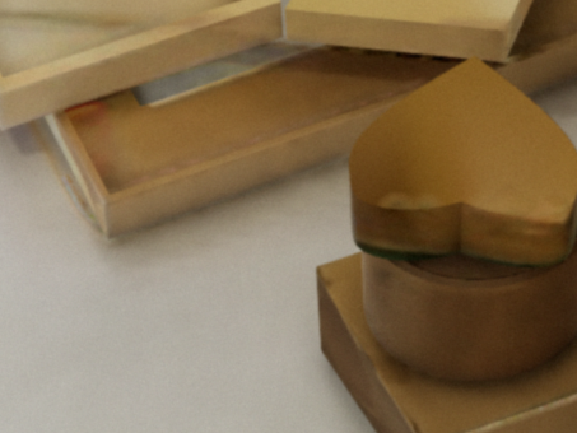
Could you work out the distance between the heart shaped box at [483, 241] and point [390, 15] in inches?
about 8.1 in
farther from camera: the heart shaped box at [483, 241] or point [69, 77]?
point [69, 77]
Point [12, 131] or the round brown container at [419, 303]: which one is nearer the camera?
the round brown container at [419, 303]
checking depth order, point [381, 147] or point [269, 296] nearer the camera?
point [381, 147]
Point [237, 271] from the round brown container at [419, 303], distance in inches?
about 5.7 in
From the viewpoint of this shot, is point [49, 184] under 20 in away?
no
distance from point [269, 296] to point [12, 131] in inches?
about 5.7 in
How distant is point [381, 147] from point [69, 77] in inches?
about 8.0 in
